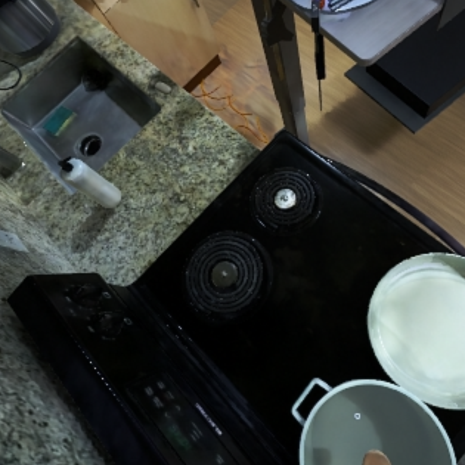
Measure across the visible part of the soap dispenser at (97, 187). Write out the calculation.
Actual span ≈ 20.3 cm
Opposite edges: (59, 161), (119, 202)
Span in the image = √((119 − 59)² + (202 − 161)²) = 73 px
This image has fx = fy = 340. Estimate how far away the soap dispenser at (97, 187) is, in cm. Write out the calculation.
Distance = focal length × actual span / span in the image = 340 × 20.3 / 73 = 94.5 cm
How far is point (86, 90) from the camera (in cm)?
133.9
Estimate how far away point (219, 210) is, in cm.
87.1
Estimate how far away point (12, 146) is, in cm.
113.8
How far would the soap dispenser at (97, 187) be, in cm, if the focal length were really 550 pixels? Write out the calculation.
Distance = focal length × actual span / span in the image = 550 × 20.3 / 73 = 152.9 cm
